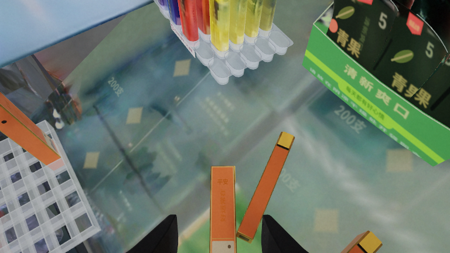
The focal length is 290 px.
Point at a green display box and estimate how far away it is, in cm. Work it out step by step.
Position in the image: (352, 75)
Edges: (312, 27), (437, 163)
Span in the image = sqrt((437 - 312)^2 + (163 - 27)^2) = 185 px
True span: about 14.3 cm
Depth = focal length * true span / span in the image = 290 * 14.3 / 185 = 22.4 cm
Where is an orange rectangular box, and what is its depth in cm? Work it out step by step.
Position in the image: (225, 188)
Edges: (209, 209), (235, 209)
Span in the image = 235 - 209 = 26 px
True span: about 1.7 cm
Depth = focal length * true span / span in the image = 290 * 1.7 / 26 = 19.0 cm
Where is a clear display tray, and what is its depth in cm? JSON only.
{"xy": [241, 60], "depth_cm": 26.7}
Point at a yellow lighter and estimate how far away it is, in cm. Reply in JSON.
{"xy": [215, 12], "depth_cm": 23.9}
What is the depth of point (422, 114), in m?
0.201
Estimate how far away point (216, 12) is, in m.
0.238
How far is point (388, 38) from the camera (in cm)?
19.7
